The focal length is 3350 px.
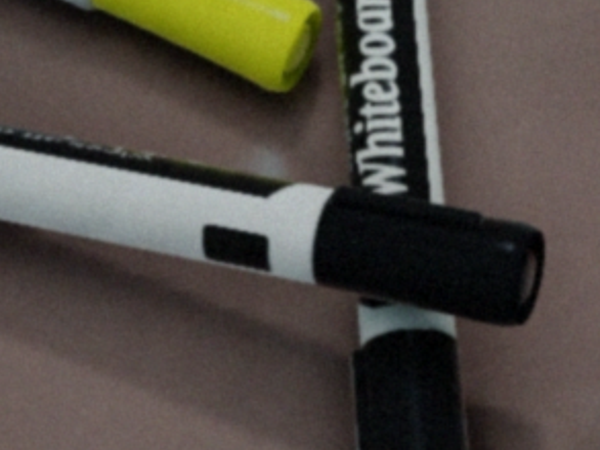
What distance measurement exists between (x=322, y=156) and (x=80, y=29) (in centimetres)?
4.8

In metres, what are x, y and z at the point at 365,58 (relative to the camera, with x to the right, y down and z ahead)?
(0.011, -0.027, 0.543)

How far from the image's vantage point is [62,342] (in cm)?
54.2

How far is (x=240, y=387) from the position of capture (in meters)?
0.54

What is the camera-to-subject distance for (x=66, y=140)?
532 millimetres

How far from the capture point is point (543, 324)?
539 millimetres

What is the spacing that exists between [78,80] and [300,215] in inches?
2.54

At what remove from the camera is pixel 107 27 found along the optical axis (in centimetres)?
56.6

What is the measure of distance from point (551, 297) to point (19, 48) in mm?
100

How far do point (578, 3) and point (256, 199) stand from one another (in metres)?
0.08

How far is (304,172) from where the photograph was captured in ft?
1.81

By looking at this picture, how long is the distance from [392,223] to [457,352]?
2.7cm

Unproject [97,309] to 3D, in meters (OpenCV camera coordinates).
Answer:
(-0.033, 0.014, 0.544)

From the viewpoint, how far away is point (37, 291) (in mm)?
546

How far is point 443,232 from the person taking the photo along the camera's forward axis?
507 millimetres

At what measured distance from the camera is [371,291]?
0.51 meters

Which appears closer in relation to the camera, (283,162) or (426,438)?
(426,438)

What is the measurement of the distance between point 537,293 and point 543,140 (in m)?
0.04

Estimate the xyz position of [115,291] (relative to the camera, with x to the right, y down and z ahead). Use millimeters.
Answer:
(-30, 11, 545)
